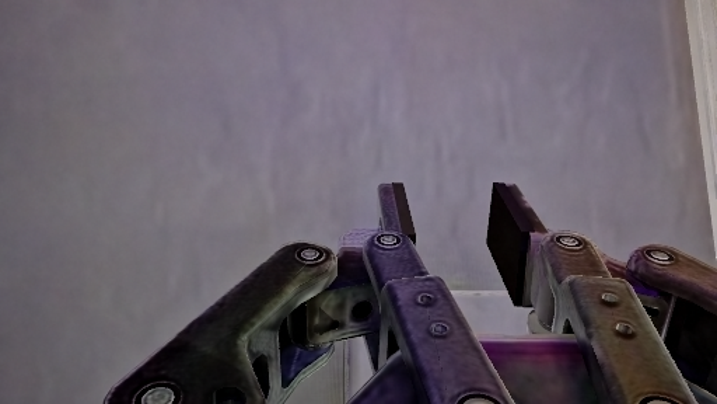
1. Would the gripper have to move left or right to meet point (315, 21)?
left
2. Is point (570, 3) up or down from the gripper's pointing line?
up
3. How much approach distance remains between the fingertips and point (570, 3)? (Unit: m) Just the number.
0.11
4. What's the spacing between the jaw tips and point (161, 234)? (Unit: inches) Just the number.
4
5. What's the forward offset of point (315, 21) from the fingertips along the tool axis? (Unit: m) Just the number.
0.09
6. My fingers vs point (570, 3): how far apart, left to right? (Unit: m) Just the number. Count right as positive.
+0.07
